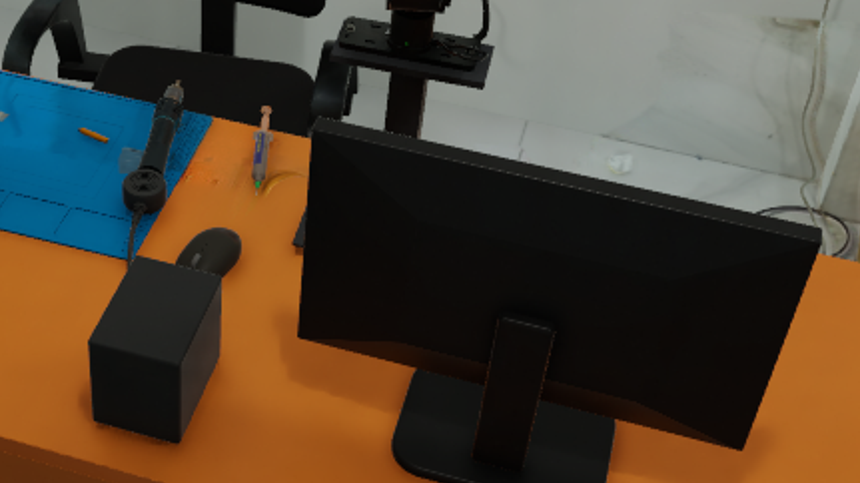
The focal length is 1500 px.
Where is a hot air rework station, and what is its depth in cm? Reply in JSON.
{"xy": [146, 356], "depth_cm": 153.3}
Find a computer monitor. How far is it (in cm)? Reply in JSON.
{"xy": [593, 320], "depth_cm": 143.6}
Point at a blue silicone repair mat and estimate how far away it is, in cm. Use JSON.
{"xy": [76, 206], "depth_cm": 189.8}
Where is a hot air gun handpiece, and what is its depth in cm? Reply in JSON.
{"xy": [150, 200], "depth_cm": 187.1}
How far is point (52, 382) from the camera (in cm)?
168.1
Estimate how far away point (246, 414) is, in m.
1.654
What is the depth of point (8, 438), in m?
1.619
